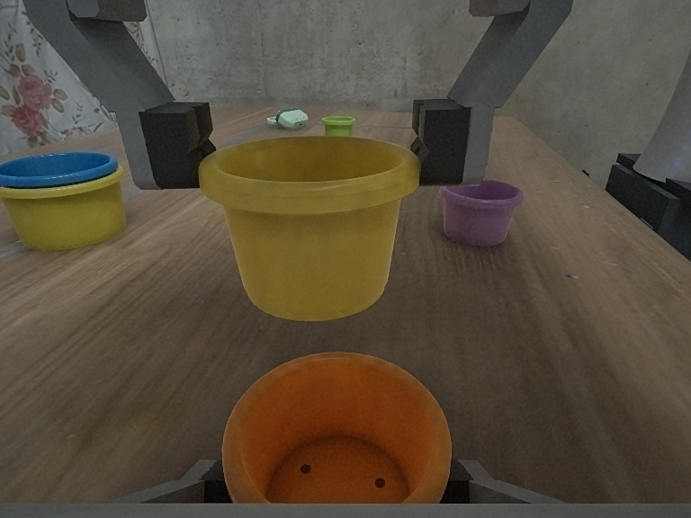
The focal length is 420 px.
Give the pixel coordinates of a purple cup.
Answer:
[472,224]

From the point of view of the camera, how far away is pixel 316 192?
78mm

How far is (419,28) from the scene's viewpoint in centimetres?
88.0

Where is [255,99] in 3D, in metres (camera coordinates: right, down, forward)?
(-0.217, -0.383, 1.006)

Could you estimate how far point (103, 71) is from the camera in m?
0.08

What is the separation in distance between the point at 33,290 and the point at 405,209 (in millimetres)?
273

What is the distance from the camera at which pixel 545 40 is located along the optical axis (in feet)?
0.26

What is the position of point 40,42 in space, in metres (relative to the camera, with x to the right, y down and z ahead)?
(-0.457, -0.325, 0.629)

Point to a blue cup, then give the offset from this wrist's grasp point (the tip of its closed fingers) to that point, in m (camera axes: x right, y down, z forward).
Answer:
(91,171), offset (-0.168, -0.122, 0.163)

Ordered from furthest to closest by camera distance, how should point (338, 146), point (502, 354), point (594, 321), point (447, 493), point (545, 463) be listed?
point (594, 321) > point (502, 354) > point (545, 463) > point (338, 146) > point (447, 493)

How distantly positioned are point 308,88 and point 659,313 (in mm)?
895

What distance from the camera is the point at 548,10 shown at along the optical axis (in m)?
0.08

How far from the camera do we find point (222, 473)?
4.07 inches

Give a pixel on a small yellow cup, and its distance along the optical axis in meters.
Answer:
[329, 261], 0.090 meters

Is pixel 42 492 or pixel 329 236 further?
pixel 42 492

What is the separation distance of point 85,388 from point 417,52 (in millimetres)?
919

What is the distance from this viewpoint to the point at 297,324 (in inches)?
8.49

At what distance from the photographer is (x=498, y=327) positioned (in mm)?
215

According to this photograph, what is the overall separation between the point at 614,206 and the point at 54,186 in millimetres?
452

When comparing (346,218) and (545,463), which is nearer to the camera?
(346,218)
